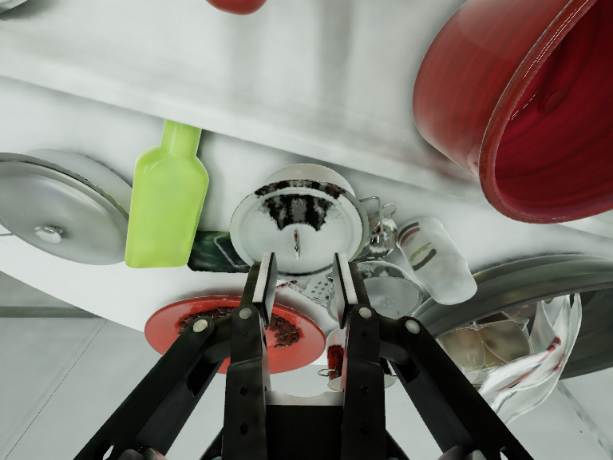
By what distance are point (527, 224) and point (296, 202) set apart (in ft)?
0.755

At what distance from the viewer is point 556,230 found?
0.689 ft

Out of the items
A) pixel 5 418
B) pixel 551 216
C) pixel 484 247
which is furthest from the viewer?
pixel 5 418

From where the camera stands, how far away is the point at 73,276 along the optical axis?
24.6cm

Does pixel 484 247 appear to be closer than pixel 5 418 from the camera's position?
Yes

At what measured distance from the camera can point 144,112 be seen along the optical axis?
111 mm

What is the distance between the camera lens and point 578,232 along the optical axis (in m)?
0.213

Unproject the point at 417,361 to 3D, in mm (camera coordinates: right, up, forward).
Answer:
(42, -49, 80)

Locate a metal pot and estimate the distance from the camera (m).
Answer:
(315, 170), 0.149 m

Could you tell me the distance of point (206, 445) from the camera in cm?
42.1

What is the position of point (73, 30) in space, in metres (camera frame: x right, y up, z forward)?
(-0.119, 0.102, 0.108)

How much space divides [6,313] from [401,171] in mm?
1060

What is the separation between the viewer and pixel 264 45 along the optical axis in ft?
0.375

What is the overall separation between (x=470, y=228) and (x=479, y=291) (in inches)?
2.66

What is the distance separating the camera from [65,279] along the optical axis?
0.249 meters

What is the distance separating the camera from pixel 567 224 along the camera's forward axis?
16.6 centimetres

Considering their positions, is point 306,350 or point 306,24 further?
point 306,350

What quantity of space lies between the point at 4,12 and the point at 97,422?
2.205 feet
